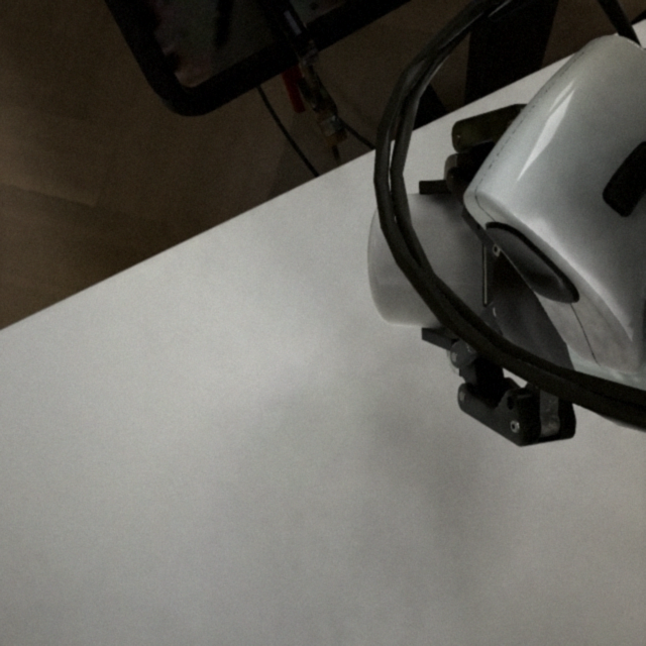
Query: How far away from the viewer does the point at (172, 118) sit? Give it in metres. Digits only.
Result: 1.41
Query: Is the point at (535, 316) more in the foreground than the point at (587, 473)? True or false?
Result: True.
Query: Between the point at (18, 87) and the point at (598, 349), what's closest to the camera?
Result: point at (598, 349)
Query: Taking depth into account, what's the distance between the point at (20, 236) and the point at (18, 87)? Give it in metres. Digits only.
Result: 0.27
Query: Estimate how far from the lens the point at (20, 236) is. Give it in metres. Digits only.
Result: 1.41
Query: Find the depth of the point at (327, 70). Give it in metres. Digits only.
Result: 1.40
